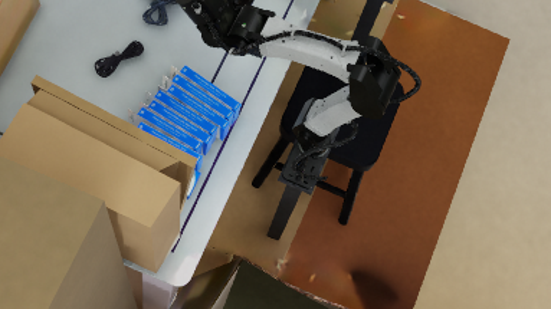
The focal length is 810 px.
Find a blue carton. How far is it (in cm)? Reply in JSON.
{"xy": [226, 114], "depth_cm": 173.0}
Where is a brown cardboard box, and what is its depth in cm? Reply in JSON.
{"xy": [48, 98], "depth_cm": 137.5}
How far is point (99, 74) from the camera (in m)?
1.770
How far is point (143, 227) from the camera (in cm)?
135.4
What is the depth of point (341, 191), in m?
2.393
